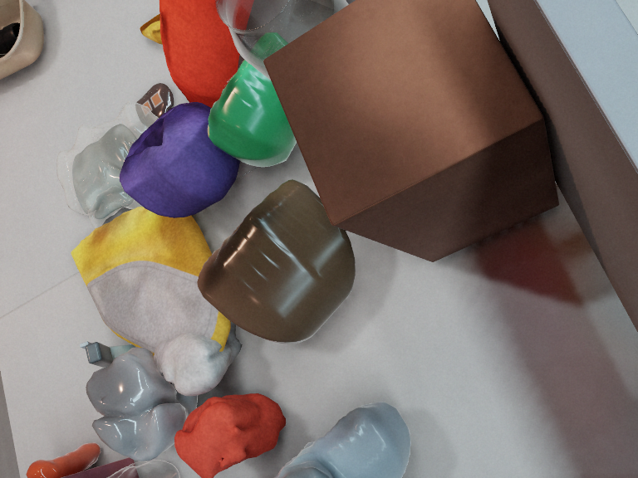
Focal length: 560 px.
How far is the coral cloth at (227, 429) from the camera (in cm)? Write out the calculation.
Actual size ≈ 10.3 cm
Endpoints: (177, 453), (279, 405)
Apparent size = √((279 - 177)² + (453 - 405)²) = 113 px
Depth = focal length · actual size / apparent size = 560 · 10.3 / 113 = 51.0 cm
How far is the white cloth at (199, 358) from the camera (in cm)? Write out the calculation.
Actual size ≈ 5.7 cm
Endpoints: (191, 332), (210, 389)
Apparent size = √((210 - 191)² + (389 - 332)²) = 60 px
Depth = focal length · actual size / apparent size = 560 · 5.7 / 60 = 53.2 cm
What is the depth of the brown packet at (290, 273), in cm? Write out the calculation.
Actual size ≈ 11.3 cm
Endpoints: (238, 226), (333, 312)
Apparent size = √((333 - 238)² + (312 - 226)²) = 128 px
Depth = focal length · actual size / apparent size = 560 · 11.3 / 128 = 49.4 cm
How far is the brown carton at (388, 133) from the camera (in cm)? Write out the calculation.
Actual size ≈ 11.8 cm
Endpoints: (308, 170), (519, 75)
Apparent size = √((519 - 308)² + (170 - 75)²) = 231 px
Depth = focal length · actual size / apparent size = 560 · 11.8 / 231 = 28.6 cm
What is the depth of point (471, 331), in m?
0.487
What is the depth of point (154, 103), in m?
0.666
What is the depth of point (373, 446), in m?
0.425
